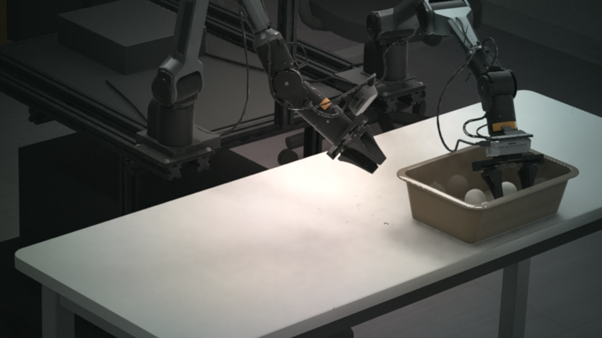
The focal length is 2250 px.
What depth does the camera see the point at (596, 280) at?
~5.8 m
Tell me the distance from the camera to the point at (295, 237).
~4.2 m
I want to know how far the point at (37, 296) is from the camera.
~5.1 m
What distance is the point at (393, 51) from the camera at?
~4.8 m
